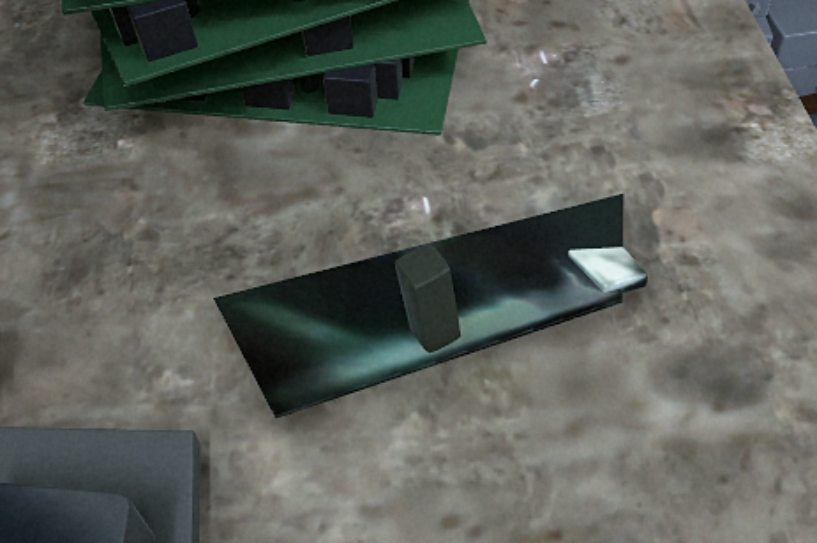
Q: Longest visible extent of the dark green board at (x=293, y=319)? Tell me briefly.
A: 0.142 meters, roughly.
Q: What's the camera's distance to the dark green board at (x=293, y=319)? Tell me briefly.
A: That's 0.320 meters.
